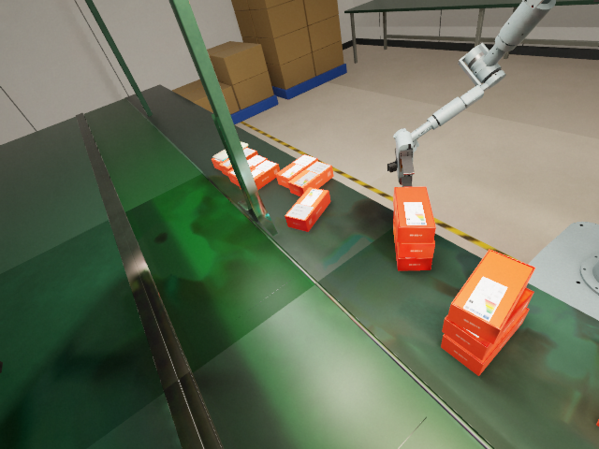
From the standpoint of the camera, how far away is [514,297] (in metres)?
0.60

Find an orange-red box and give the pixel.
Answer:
(316,206)

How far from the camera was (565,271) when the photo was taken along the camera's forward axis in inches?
46.51

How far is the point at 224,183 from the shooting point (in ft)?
4.91

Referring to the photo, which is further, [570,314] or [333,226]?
[333,226]

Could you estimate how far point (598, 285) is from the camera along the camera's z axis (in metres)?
1.10

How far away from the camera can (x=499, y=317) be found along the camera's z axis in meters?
0.57

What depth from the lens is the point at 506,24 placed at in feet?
2.98

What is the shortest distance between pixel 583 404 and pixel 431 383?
0.875 feet

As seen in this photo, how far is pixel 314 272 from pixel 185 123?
5.963 feet

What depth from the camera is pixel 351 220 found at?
1111 millimetres

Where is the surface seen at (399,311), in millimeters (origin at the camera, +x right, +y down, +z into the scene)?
(261, 227, 810)

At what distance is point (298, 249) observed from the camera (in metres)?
1.06

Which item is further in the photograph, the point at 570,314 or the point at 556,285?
the point at 556,285

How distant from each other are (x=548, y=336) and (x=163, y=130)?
7.861 ft

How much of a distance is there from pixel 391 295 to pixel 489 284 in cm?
26.8

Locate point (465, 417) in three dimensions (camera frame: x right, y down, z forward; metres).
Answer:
(0.329, 0.382, 0.611)

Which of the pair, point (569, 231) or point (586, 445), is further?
point (569, 231)
